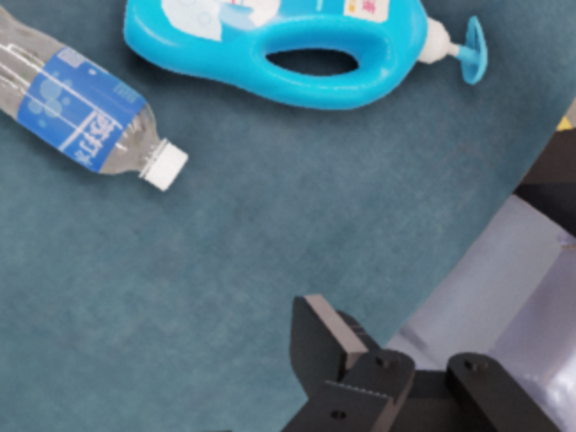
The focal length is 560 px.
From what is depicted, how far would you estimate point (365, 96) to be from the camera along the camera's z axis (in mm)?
402

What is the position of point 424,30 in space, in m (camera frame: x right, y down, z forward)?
(0.111, -0.140, 0.410)

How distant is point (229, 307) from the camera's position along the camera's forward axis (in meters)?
0.421

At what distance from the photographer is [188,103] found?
409 mm

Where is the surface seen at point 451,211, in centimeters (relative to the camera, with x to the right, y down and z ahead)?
(14.4, -0.4, 47.7)

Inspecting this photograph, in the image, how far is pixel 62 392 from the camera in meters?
0.385

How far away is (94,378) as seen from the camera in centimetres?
39.2

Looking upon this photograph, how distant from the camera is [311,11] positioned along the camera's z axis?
0.370 m

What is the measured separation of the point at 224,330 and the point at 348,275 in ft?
0.358

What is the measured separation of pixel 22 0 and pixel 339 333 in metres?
0.377

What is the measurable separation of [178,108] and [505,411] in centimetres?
35.6

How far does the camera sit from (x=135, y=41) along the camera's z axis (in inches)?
13.90

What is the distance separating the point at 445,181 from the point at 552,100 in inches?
6.29

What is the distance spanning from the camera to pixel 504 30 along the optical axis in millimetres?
496

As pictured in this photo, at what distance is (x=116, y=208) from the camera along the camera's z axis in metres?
0.395

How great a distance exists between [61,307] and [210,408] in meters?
0.142

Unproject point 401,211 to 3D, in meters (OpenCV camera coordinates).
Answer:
(0.096, -0.004, 0.462)
